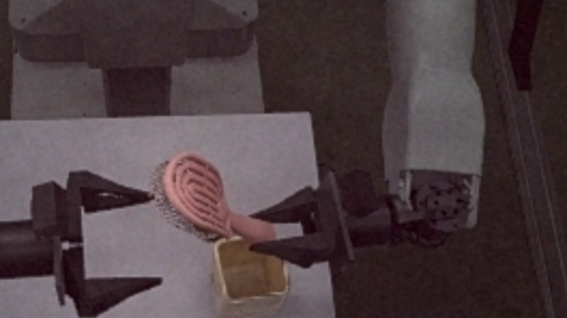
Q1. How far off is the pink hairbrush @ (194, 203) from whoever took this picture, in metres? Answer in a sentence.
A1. It's about 0.71 metres away.

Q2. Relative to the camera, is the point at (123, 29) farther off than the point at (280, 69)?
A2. no

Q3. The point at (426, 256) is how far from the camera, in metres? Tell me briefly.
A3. Close to 1.78 metres.

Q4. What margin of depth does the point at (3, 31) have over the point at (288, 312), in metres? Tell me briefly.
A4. 0.84 metres, approximately.

